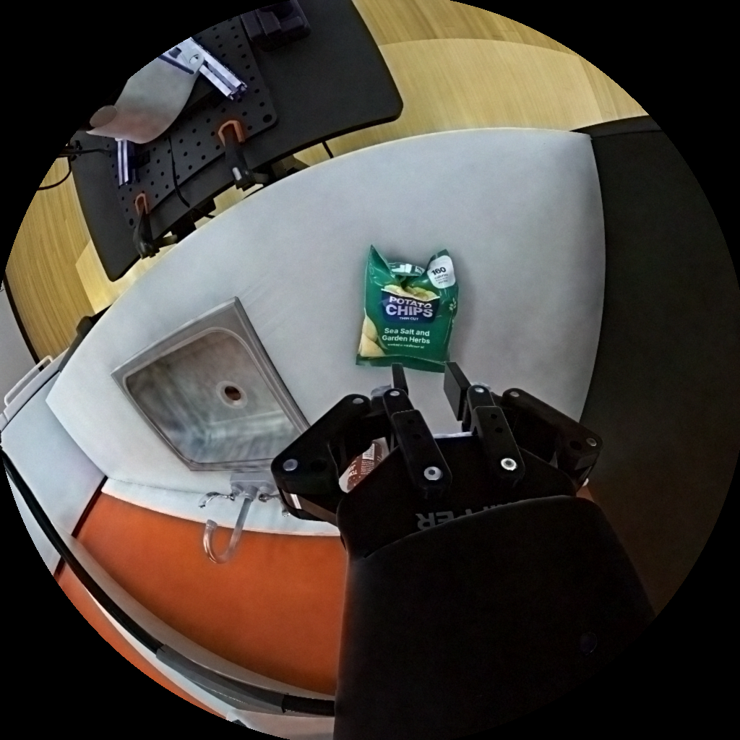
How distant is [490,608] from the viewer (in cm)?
2.3

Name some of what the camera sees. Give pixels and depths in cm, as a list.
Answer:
- green chip packet [393, 295]: 25.7 cm
- faucet spout [244, 509]: 49.2 cm

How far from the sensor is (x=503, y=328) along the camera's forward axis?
1.050 ft

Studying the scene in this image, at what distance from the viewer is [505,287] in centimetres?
28.9

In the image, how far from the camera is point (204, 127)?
0.185 metres

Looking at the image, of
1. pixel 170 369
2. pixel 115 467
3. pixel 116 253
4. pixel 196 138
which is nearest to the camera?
pixel 196 138

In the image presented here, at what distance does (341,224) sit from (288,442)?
0.459m

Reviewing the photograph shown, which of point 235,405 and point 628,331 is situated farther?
point 235,405

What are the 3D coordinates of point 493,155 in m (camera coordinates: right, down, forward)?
(0.138, -0.240, 0.199)

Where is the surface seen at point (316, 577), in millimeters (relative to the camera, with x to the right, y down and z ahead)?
(-112, 437, 422)

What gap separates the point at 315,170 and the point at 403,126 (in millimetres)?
945

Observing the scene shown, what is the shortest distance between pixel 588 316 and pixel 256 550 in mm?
841

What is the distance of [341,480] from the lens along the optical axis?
536 mm

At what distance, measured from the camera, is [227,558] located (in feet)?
1.237

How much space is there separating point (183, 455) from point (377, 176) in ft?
2.506

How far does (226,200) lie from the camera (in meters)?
0.911

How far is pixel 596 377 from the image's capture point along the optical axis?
338 mm

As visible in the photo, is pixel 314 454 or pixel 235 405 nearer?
pixel 314 454
